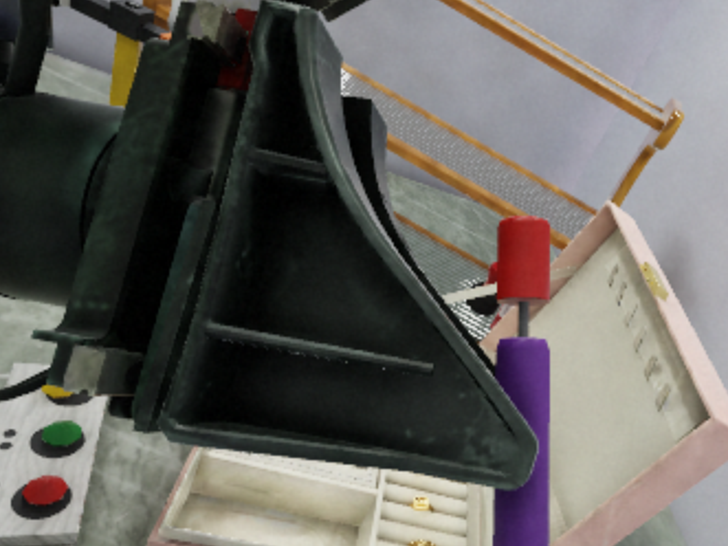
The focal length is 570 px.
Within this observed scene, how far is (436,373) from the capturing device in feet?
0.45

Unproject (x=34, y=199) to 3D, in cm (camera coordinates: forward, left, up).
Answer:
(16.1, 6.9, 1.6)

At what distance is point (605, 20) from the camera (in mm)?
799

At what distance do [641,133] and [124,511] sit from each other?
0.74 m

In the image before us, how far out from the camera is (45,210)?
16.0 centimetres

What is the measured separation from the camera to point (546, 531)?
0.13 metres

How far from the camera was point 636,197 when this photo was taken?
0.73 meters

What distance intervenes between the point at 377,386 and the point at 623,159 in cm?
77.9

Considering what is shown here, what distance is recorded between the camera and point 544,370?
0.14 metres

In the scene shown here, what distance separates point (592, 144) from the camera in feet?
2.95

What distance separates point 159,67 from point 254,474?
0.834ft

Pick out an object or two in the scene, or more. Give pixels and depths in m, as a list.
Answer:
- white rectangular block [3, 527]: 0.360 m

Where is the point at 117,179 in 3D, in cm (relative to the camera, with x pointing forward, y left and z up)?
(14.5, 4.7, 1.9)

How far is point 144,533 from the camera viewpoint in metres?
0.38
